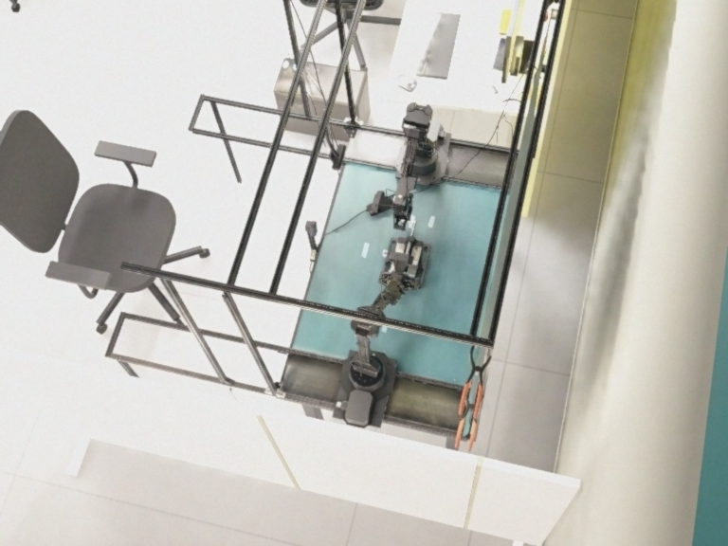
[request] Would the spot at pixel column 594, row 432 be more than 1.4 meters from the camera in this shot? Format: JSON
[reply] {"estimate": true}
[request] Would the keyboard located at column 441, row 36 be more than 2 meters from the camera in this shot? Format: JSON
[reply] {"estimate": true}
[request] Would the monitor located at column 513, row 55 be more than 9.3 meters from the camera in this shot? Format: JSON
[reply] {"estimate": false}
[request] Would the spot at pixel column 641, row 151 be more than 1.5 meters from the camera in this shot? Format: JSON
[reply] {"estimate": true}
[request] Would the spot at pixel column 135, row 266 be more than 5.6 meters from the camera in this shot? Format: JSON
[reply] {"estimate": false}
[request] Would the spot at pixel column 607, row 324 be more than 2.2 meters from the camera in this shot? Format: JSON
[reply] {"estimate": true}
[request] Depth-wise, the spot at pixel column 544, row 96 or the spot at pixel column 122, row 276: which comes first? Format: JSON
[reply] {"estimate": "spot at pixel column 544, row 96"}
